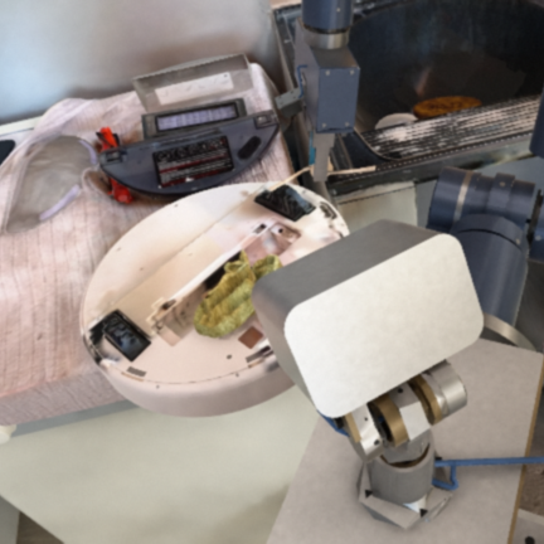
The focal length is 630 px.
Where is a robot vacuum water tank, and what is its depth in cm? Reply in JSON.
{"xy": [249, 134], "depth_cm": 101.4}
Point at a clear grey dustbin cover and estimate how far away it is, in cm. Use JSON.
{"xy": [204, 79], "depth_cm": 111.1}
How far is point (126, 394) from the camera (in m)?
0.730
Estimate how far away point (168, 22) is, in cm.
120.4
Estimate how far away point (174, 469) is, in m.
1.084
